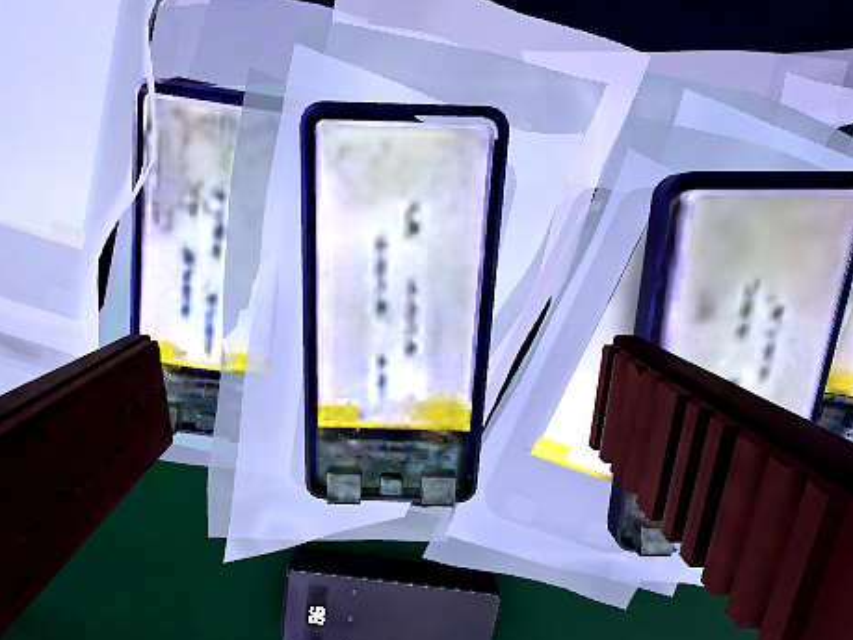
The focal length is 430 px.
For the power bank seen at (459, 620), what's the left/right correction for the gripper? (Unit: m) Answer in JSON. Positive means left. -> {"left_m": -0.049}
For the translucent packaging seen at (694, 112), what's the left/right correction for the gripper? (Unit: m) Answer in JSON. Positive means left. -> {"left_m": -0.109}
For the open power bank seen at (420, 293), what's the left/right correction for the gripper? (Unit: m) Answer in JSON. Use signs: + is left. -> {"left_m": -0.012}
For the surface at (164, 616), what's the left/right correction for the gripper? (Unit: m) Answer in JSON. Use signs: + is left. -> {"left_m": 0.157}
For the surface at (160, 101), what's the left/right correction for the gripper? (Unit: m) Answer in JSON. Count left as positive. -> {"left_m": 0.080}
For the surface at (296, 572), what's the left/right correction for the gripper? (Unit: m) Answer in JSON. Count left as positive. -> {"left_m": 0.055}
In the wrist cam, what up/down offset separates the end effector's pointing axis from the translucent packaging seen at (694, 112)? (Unit: m) Answer in JSON. Count up as positive. -> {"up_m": 0.064}
